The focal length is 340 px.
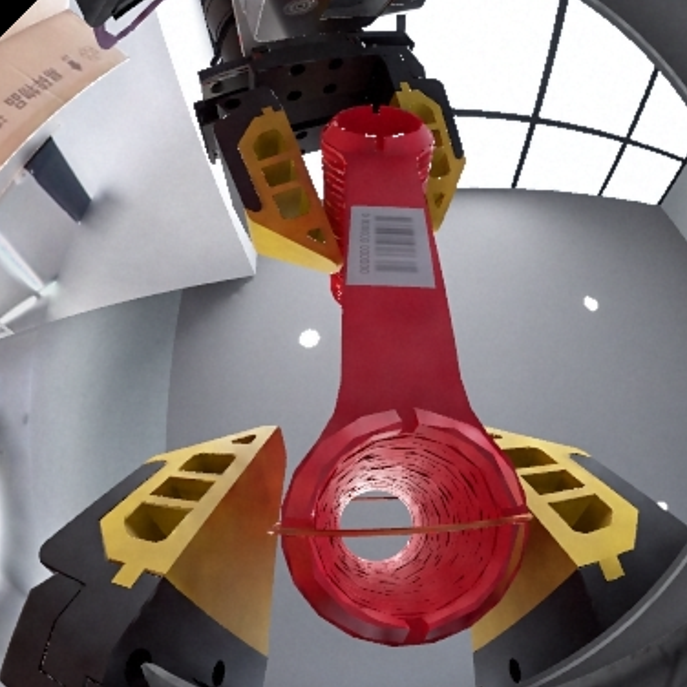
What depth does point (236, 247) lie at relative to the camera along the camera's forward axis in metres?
1.75

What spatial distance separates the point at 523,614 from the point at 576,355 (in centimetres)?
193.7

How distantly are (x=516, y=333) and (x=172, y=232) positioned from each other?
1.90 m

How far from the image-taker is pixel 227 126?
0.311 ft

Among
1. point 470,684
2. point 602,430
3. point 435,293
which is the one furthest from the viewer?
point 602,430

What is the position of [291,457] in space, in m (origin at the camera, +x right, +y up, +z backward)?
(-0.235, -0.502, -1.429)

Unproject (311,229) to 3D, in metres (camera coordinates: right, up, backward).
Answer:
(-0.011, 0.040, -0.113)

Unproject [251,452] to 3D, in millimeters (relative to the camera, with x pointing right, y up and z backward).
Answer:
(-22, -25, -73)

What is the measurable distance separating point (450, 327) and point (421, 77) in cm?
12.0

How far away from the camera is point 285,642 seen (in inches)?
40.11

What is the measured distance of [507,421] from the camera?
1.41 meters

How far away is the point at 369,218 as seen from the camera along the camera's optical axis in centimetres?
7.4

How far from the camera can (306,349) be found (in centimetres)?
168.5

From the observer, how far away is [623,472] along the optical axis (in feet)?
3.93

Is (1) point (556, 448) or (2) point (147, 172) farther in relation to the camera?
(2) point (147, 172)

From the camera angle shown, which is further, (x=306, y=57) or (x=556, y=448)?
(x=306, y=57)

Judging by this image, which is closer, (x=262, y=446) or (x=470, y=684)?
(x=262, y=446)

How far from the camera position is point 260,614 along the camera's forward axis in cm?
6.2

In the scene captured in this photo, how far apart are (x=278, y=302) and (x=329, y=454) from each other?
1852 mm

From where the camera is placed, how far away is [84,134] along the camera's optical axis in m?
0.97

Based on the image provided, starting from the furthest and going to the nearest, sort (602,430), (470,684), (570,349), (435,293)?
(570,349)
(602,430)
(470,684)
(435,293)

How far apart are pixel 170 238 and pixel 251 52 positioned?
182.1 centimetres
